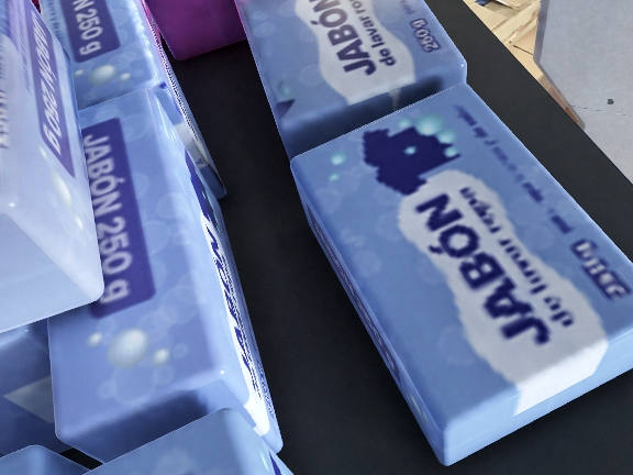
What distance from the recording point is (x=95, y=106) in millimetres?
177

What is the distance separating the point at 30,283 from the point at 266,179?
12.2 centimetres

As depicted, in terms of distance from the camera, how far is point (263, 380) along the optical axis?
18.0 cm

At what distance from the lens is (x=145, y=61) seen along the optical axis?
0.193m

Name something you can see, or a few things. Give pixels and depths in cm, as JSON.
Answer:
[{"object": "blue laundry soap", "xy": [456, 317], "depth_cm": 15.1}]

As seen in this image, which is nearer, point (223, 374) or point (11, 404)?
point (223, 374)

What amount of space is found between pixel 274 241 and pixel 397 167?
0.059 meters

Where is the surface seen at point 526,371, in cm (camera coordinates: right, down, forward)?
(4.9, 3.1, 14.0)

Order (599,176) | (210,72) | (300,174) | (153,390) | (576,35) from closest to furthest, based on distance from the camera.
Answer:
(153,390) → (300,174) → (599,176) → (210,72) → (576,35)

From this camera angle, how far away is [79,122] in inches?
6.75

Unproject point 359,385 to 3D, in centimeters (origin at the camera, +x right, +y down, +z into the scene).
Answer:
(1.3, 4.5, 18.4)

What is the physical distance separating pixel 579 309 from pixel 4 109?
0.134 m

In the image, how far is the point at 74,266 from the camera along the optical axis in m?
0.125

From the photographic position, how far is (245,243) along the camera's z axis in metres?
0.221

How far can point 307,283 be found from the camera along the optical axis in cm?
20.7

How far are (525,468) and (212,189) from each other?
0.140 metres

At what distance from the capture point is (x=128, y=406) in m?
0.124

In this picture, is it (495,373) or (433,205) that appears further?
(433,205)
